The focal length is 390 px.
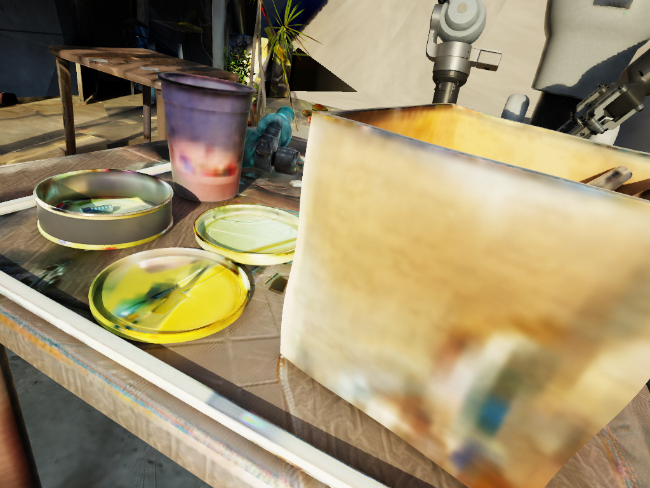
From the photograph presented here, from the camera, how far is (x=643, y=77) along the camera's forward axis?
0.490 metres

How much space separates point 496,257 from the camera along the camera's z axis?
0.169 meters

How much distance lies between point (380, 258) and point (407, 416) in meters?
0.104

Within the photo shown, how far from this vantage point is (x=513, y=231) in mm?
159

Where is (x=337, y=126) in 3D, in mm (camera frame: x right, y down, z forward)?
(7, -62, 205)

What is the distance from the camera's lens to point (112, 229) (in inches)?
14.78

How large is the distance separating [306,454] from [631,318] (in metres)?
0.172

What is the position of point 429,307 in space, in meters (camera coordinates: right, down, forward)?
(0.056, 0.034, 0.206)

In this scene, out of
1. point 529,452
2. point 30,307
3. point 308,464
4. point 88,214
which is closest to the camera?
point 529,452

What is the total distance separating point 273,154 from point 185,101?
0.682 ft

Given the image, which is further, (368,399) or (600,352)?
(368,399)

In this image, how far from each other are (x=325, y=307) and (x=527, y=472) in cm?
13.7

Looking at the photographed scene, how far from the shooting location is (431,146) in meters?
0.171

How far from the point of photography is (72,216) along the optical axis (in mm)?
362

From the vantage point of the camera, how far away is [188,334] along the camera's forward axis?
288 mm

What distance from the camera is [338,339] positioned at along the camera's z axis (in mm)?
248
